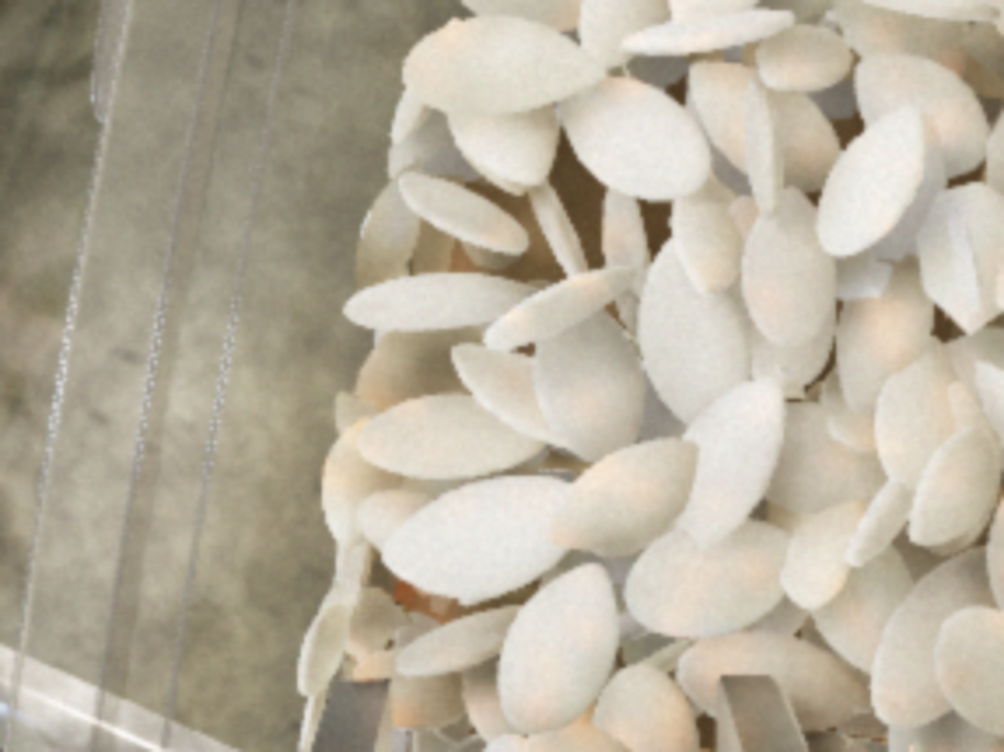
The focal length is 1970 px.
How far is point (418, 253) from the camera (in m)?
0.22
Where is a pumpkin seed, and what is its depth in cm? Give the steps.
Position in the image: (606, 505)
Endpoints: (546, 538), (698, 462)
Span in pixels = √((698 − 546)² + (538 − 462)²) = 170 px
True span ≈ 1.7 cm
Distance from the camera = focal length × true span ÷ span in pixels = 1970 × 1.7 ÷ 170 = 19.7 cm
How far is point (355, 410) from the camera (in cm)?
21.5
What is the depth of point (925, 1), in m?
0.19
